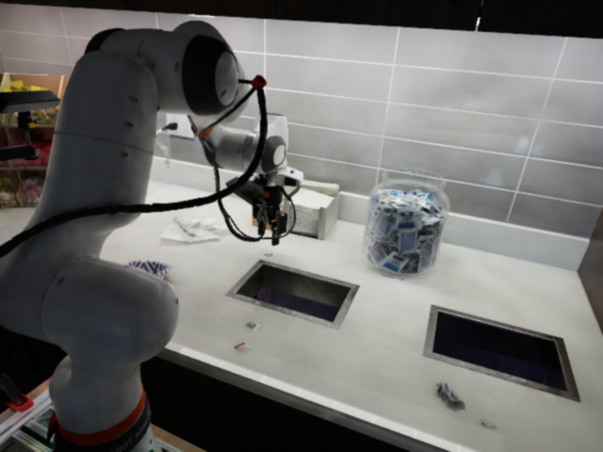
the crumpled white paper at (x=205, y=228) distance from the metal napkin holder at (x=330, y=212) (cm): 38.7
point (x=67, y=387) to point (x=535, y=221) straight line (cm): 120.4
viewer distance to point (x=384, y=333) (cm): 89.2
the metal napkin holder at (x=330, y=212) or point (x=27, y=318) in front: point (x=27, y=318)
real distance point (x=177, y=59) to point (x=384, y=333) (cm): 67.9
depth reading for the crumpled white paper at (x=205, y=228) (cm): 124.4
